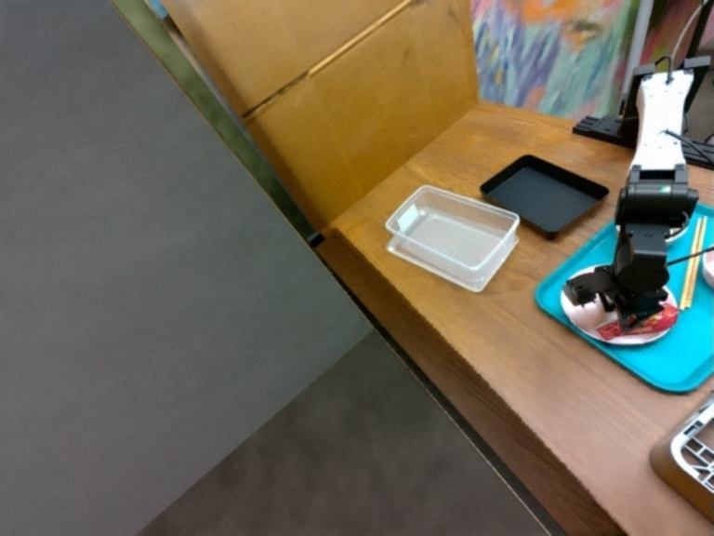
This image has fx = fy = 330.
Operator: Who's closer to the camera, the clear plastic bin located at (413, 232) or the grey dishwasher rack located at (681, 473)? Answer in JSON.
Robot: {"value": "grey dishwasher rack"}
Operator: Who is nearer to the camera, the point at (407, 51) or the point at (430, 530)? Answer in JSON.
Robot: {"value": "point at (407, 51)"}
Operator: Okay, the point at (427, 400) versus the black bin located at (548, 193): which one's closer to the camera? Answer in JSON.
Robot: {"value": "black bin located at (548, 193)"}
